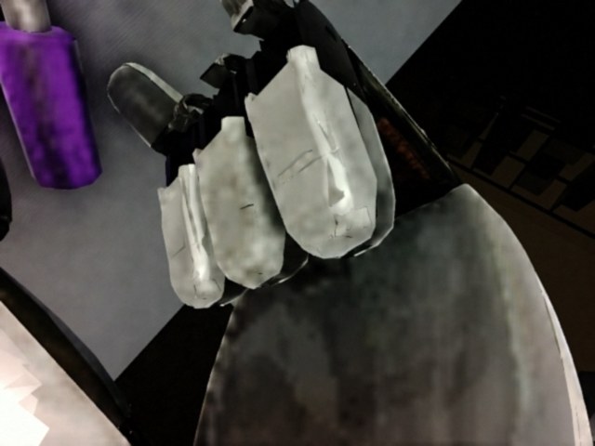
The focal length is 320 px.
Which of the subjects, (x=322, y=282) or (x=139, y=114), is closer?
(x=322, y=282)

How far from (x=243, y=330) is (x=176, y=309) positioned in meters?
0.17

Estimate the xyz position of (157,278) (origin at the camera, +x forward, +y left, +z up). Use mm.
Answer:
(212, 91, -36)

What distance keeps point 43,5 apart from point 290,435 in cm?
12.0

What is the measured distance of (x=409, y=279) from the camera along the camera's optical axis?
0.211ft

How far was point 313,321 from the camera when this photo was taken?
0.08m

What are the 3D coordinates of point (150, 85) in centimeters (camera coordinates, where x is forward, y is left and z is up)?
(11.4, 5.2, 4.8)

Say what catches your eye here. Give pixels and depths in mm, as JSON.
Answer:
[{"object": "purple-handled rod", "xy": [49, 81], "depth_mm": 89}]

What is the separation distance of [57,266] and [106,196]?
0.04 m

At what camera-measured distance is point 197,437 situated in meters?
0.09

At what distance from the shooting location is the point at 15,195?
4.78 inches

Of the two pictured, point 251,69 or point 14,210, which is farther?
point 14,210

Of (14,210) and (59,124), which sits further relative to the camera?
(14,210)

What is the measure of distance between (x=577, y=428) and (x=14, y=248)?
0.18 meters

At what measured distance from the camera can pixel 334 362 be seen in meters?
0.07

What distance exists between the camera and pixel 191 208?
71 millimetres

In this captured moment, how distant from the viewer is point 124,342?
8.85 inches

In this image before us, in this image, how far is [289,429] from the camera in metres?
0.06
